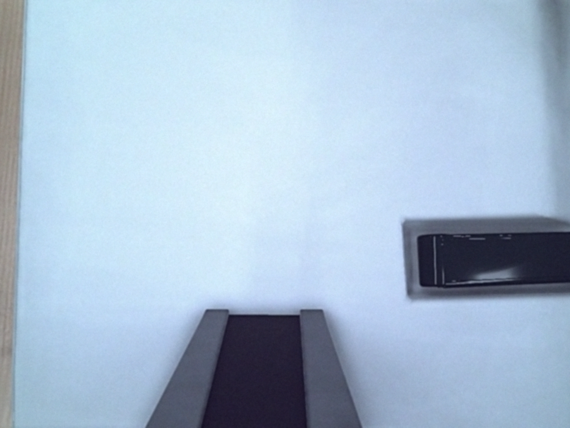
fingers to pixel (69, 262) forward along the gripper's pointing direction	0.6 cm
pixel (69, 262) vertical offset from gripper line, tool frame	1.9 cm up
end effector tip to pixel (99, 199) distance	4.6 cm
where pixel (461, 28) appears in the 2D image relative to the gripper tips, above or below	Above
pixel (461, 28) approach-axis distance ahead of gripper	2.3 cm
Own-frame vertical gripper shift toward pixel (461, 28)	Up
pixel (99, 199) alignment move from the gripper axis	3.2 cm left / 3.0 cm up
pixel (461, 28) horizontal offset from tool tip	4.0 cm right
